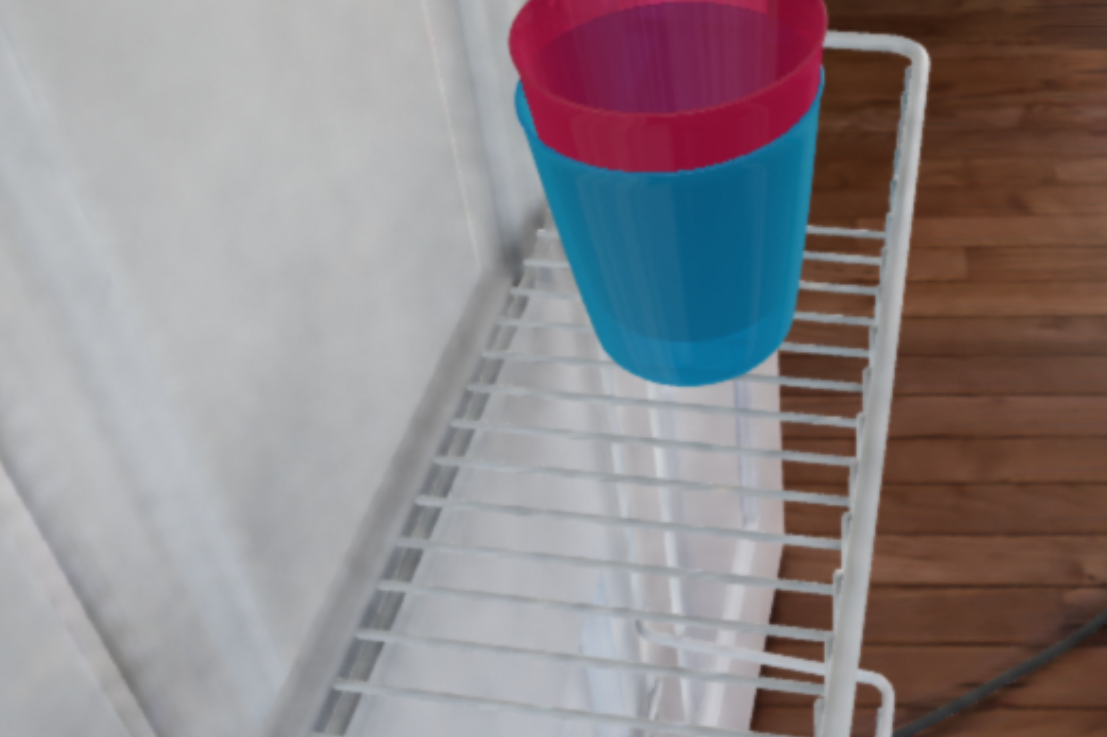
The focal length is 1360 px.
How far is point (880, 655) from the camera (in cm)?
116.4
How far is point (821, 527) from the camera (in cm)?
127.2
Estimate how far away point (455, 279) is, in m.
0.382
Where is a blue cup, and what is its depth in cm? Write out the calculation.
Location: (706, 270)
Opposite edges: (558, 234), (807, 224)
Apparent span = √((807 - 558)² + (234 - 224)²) = 249 px
Physical span ≈ 6.3 cm
Depth = focal length · physical span / apparent span = 1360 · 6.3 / 249 = 34.4 cm
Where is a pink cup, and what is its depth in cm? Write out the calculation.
Location: (719, 35)
Opposite edges: (512, 59), (822, 59)
Apparent span = 822 - 512 = 310 px
Physical span ≈ 7.8 cm
Depth = focal length · physical span / apparent span = 1360 · 7.8 / 310 = 34.2 cm
